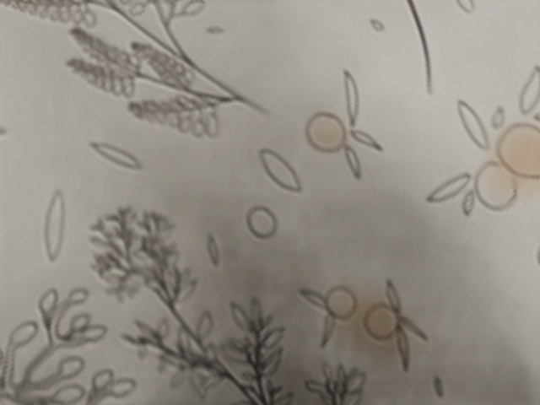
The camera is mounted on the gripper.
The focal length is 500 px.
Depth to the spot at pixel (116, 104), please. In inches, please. The depth is 4.0 in.
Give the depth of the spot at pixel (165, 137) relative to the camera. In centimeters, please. Its depth is about 10.2 cm.
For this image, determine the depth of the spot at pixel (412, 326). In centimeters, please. Approximately 10.0 cm.
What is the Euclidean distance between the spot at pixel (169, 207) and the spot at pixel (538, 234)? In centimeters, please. Roughly 7.6 cm in a straight line.
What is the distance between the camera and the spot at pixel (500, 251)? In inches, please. Its depth is about 4.0 in.
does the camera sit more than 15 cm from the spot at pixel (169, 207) no
